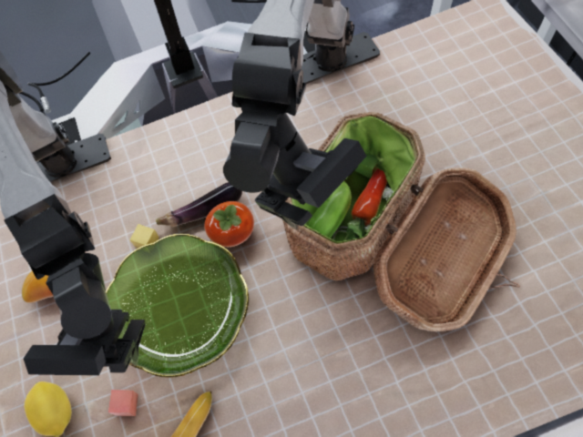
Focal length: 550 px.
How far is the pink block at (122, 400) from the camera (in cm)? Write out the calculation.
Physical size: about 4.1 cm
Opposite edges: (121, 415), (124, 389)
Size in pixels = sqrt((124 - 121)^2 + (415 - 389)^2) = 26 px
Distance = focal length * physical size / size in pixels = 550 * 4.1 / 26 = 86.7 cm
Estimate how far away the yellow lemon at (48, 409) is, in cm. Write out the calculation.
Physical size: about 7.8 cm
Opposite edges: (26, 396), (69, 421)
Size in pixels = sqrt((69 - 26)^2 + (421 - 396)^2) = 50 px
Distance = focal length * physical size / size in pixels = 550 * 7.8 / 50 = 85.8 cm
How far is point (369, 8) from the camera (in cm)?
221.8
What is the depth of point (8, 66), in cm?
76.4
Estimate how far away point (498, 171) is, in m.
1.00
